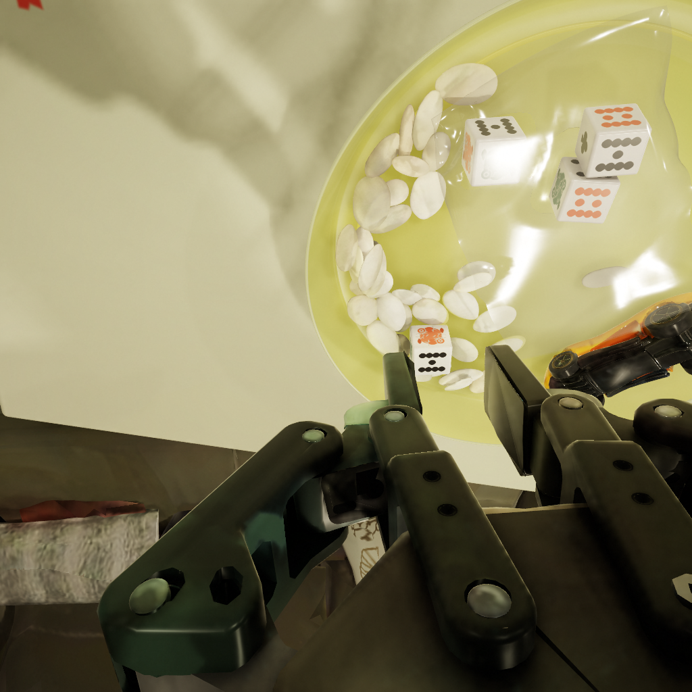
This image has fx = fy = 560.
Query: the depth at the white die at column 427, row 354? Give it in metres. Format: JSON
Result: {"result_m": 0.226}
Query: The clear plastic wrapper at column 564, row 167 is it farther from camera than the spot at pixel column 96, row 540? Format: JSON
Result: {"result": false}
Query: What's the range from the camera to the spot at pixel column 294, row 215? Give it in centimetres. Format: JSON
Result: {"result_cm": 20.5}
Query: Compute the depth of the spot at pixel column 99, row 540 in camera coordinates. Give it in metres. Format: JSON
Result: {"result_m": 1.591}
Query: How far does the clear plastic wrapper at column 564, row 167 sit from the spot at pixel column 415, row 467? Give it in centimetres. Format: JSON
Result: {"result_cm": 12.0}
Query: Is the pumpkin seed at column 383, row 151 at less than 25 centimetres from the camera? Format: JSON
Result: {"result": true}
